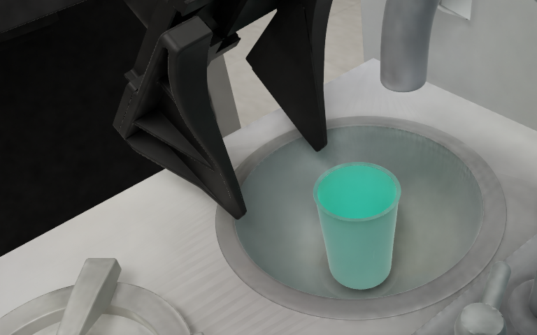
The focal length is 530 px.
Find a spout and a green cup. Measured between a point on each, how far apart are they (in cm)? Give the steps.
Spout: at (405, 33), depth: about 19.8 cm
Green cup: at (366, 213), depth: about 33.7 cm
Gap in the image plane: about 7.9 cm
Depth gap = 33.7 - 19.8 = 13.9 cm
Straight-line distance = sqrt(gap in the image plane^2 + depth gap^2) = sqrt(7.9^2 + 13.9^2) = 16.0 cm
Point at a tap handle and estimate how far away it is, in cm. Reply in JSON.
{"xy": [493, 323], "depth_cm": 16.8}
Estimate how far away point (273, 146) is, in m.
0.355
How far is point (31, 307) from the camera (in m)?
0.271
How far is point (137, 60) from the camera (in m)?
0.287
